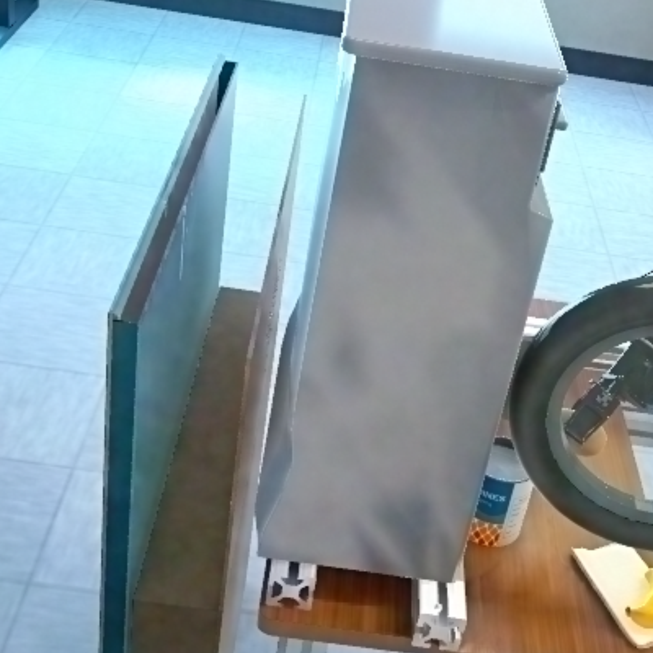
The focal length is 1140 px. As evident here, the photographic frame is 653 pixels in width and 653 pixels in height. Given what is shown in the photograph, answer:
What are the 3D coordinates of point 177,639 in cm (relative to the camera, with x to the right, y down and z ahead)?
(-15.3, 32.0, 116.3)

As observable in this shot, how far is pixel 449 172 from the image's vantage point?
2.448 feet

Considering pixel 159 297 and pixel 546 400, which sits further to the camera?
pixel 159 297

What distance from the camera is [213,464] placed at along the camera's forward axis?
132.8 cm

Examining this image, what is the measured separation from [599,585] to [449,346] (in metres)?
0.33

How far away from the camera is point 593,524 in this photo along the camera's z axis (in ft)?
3.01

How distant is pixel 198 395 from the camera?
1436 mm

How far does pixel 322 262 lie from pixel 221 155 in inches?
28.00

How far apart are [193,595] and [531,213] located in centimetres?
59.2

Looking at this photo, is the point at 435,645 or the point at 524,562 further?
the point at 524,562

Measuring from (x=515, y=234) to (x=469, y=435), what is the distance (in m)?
0.17

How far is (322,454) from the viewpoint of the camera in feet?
2.88

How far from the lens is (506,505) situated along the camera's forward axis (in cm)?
102.0

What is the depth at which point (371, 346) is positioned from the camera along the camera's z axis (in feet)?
2.70

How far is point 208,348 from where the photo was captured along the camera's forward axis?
5.011 ft

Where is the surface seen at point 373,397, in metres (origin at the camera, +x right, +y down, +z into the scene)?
(0.035, 0.053, 0.846)

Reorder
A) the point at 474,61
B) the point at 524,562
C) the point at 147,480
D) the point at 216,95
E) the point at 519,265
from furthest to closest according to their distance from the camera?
the point at 216,95 → the point at 147,480 → the point at 524,562 → the point at 519,265 → the point at 474,61
